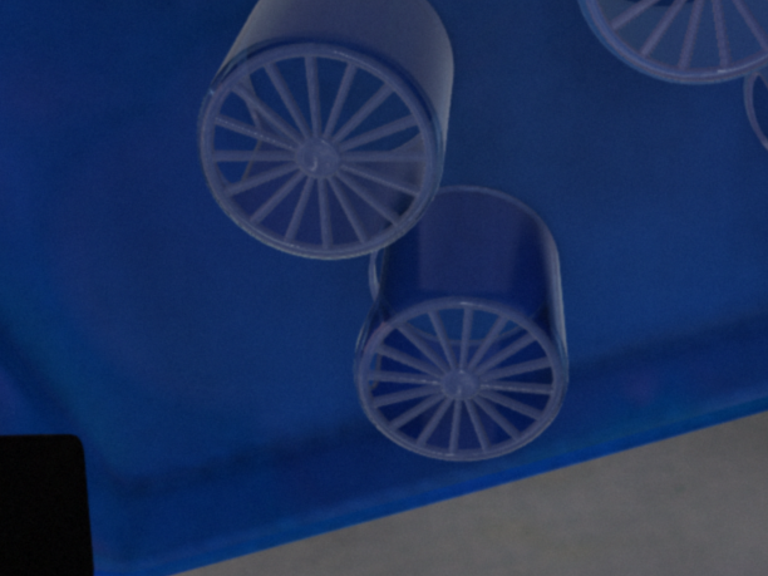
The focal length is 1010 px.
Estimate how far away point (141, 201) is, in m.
0.289
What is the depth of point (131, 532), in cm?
33.3
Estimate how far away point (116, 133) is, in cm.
27.8
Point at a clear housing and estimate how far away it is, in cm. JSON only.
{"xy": [449, 245], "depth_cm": 25.9}
